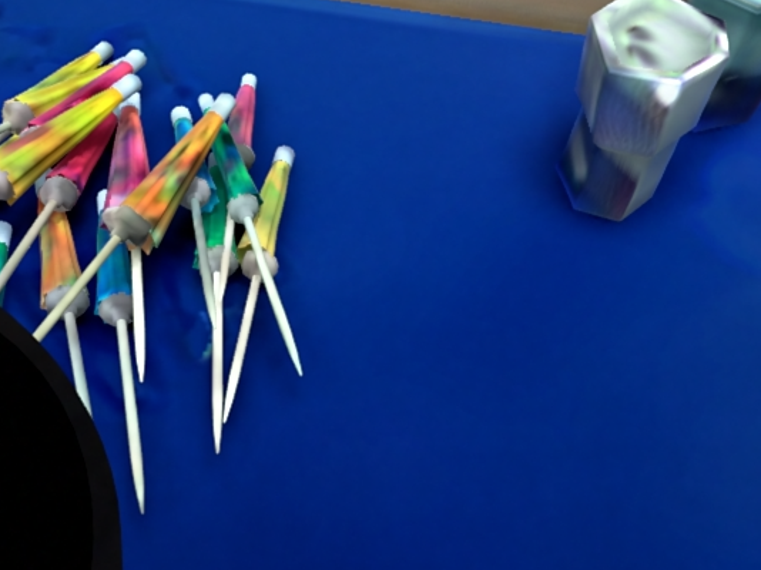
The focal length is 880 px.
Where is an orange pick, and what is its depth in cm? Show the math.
Location: (136, 228)
Opposite edges: (120, 203), (159, 242)
Apparent size = sqrt((159 - 120)^2 + (242 - 203)^2) = 55 px
Actual size: about 1.2 cm
Distance from the camera = focal length * actual size / apparent size = 880 * 1.2 / 55 = 19.2 cm
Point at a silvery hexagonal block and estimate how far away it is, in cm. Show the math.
Location: (633, 138)
Opposite edges: (575, 80), (686, 132)
Apparent size = sqrt((686 - 575)^2 + (132 - 80)^2) = 123 px
Actual size: about 3.4 cm
Distance from the camera = focal length * actual size / apparent size = 880 * 3.4 / 123 = 24.3 cm
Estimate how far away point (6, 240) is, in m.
0.214
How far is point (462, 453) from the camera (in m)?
0.195
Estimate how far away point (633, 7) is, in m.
0.251
